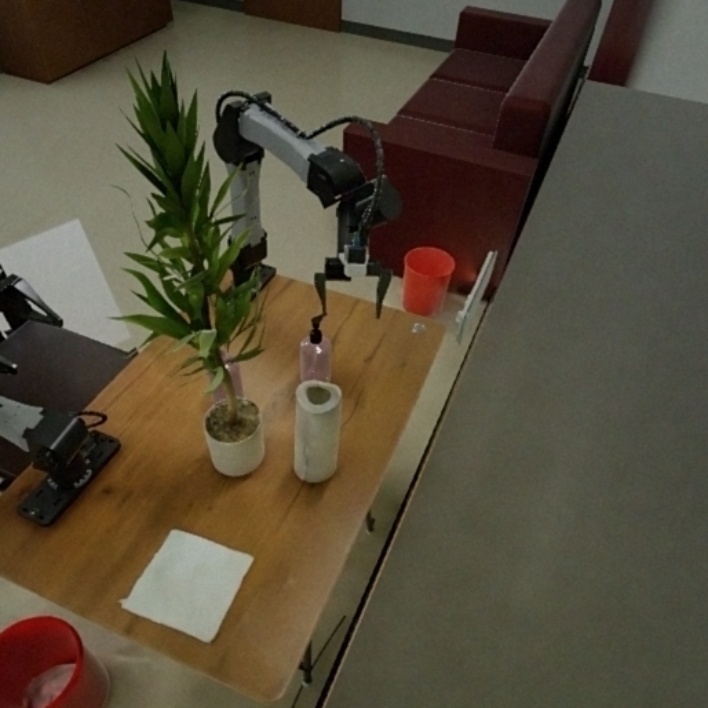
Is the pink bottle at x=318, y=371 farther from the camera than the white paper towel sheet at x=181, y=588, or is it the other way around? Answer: The pink bottle.
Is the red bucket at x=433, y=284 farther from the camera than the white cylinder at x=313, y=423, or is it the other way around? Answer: The red bucket.
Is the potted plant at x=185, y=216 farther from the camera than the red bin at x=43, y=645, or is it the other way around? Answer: The red bin.
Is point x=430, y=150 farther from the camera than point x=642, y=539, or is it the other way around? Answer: Point x=430, y=150.
